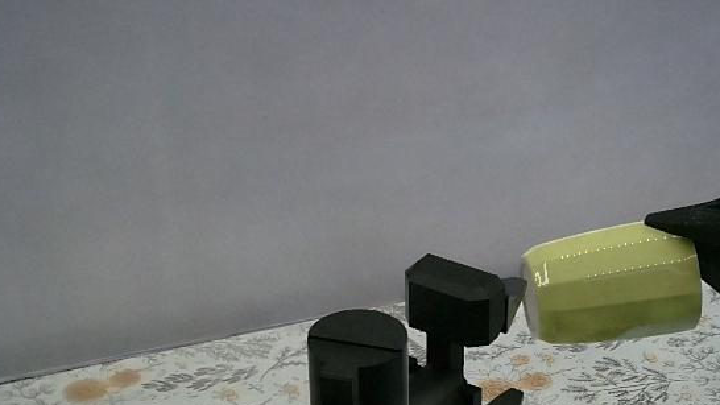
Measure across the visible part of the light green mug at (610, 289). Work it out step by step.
True span ≈ 8.0 cm
Endpoints: (603, 228), (617, 340)
Apparent span = √((617 − 603)² + (340 − 228)²) = 113 px
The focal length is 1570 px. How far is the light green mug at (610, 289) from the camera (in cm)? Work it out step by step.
Distance from the camera = focal length × true span / apparent span = 1570 × 8.0 / 113 = 111.2 cm
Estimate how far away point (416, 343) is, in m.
1.552
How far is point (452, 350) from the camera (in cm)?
97.6
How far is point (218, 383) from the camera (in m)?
1.497
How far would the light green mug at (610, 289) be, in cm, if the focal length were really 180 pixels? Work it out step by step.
Distance from the camera = focal length × true span / apparent span = 180 × 8.0 / 113 = 12.7 cm
